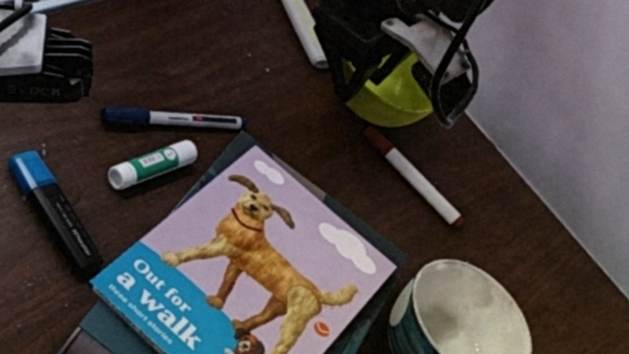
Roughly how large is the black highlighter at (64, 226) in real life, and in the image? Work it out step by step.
Physical size ≈ 7.4 cm
Opposite edges: (40, 187), (91, 270)
Size in pixels = √((91 − 40)² + (270 − 187)²) = 97 px
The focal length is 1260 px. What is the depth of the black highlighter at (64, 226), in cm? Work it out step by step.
Distance = focal length × physical size ÷ size in pixels = 1260 × 7.4 ÷ 97 = 96.1 cm
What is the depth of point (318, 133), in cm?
116.3
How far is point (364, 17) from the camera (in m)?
1.082
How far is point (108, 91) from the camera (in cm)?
107.6
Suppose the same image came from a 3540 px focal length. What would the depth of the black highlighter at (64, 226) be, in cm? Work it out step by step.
Distance = focal length × physical size ÷ size in pixels = 3540 × 7.4 ÷ 97 = 270.1 cm
